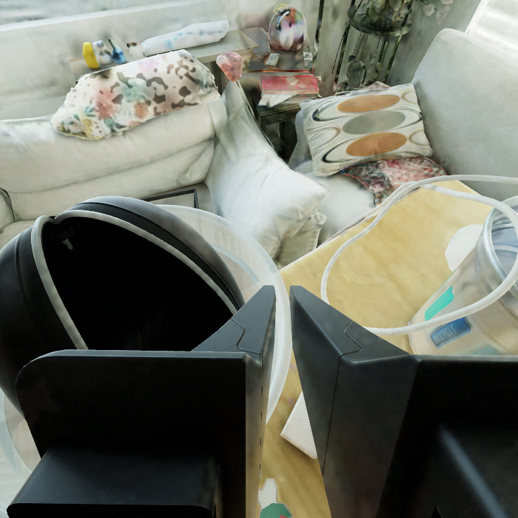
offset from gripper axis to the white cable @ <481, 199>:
right 11.9 centimetres, up 2.6 centimetres
